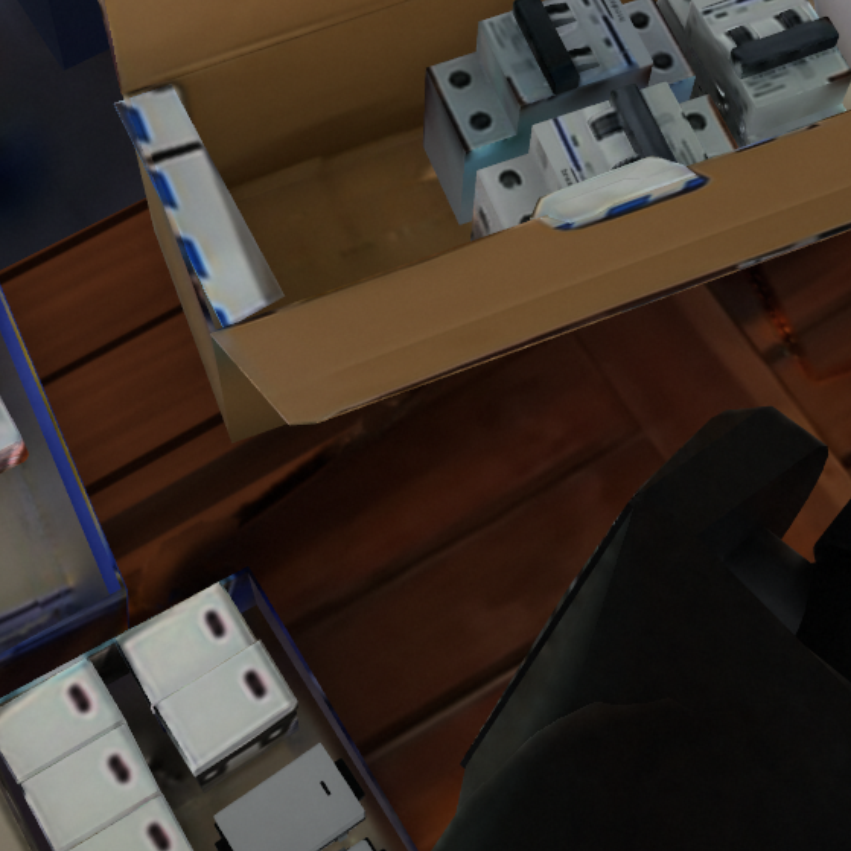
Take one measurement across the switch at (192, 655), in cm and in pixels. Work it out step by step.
Real span ~ 3.9 cm
Opposite edges: (138, 685), (247, 625)
Span in pixels = sqrt((247 - 138)**2 + (685 - 625)**2) = 124 px
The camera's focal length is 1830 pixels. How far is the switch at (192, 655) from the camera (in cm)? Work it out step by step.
Depth = focal length * real span / span in pixels = 1830 * 3.9 / 124 = 57.6 cm
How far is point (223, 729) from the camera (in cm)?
57.2
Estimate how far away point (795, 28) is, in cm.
64.9
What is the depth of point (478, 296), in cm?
54.8
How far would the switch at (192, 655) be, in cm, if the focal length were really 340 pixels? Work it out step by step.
Depth = focal length * real span / span in pixels = 340 * 3.9 / 124 = 10.7 cm
